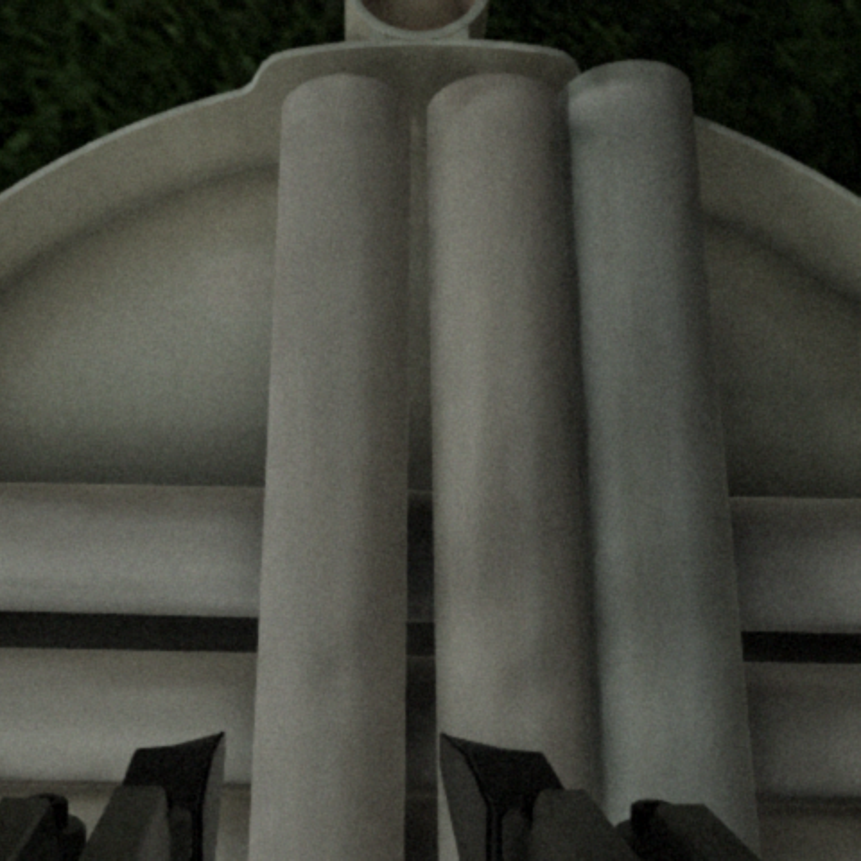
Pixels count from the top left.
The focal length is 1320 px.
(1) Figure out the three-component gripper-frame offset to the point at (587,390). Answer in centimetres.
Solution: 5.3 cm to the right, 6.1 cm up, 4.4 cm forward
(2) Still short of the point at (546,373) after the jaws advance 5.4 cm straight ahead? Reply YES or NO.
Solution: NO
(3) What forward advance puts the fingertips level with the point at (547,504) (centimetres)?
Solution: about 2.9 cm
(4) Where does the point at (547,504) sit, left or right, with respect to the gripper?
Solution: right
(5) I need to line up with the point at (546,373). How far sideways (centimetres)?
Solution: 4.4 cm to the right
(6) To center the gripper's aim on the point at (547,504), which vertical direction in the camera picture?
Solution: up
